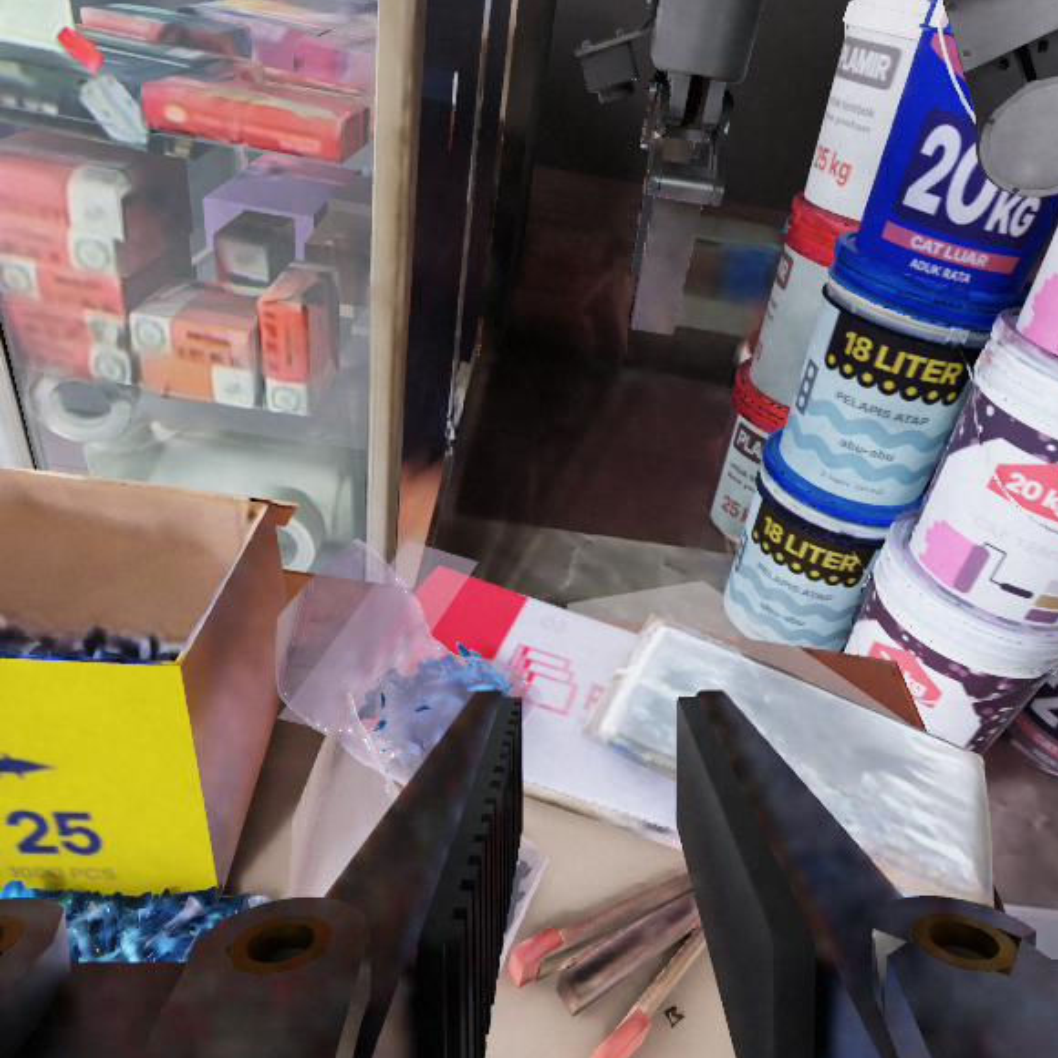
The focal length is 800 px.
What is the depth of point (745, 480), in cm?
181.5
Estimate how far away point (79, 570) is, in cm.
30.6
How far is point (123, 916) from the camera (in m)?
0.255
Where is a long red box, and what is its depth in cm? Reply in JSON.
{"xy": [234, 123], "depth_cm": 64.8}
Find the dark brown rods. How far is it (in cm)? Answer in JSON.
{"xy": [668, 920], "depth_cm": 27.8}
